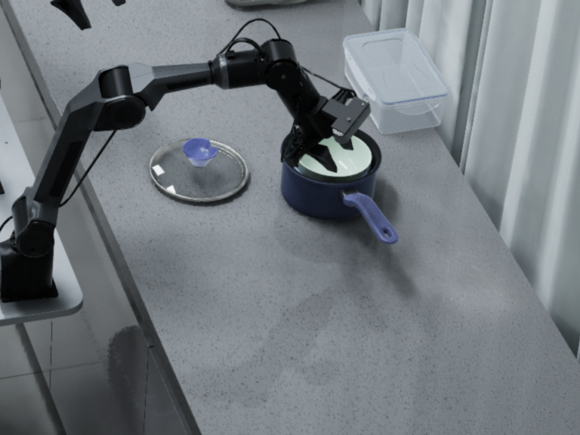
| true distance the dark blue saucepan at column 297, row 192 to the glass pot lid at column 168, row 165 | 0.23 meters |
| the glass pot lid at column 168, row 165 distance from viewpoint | 4.65 meters |
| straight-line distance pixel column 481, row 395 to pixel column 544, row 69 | 0.53 meters |
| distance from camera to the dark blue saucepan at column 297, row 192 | 4.59 meters |
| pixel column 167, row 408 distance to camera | 4.46 meters |
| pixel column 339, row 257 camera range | 4.53 meters |
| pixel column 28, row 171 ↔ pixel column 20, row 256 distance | 0.38 meters |
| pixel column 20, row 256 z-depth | 4.46 meters |
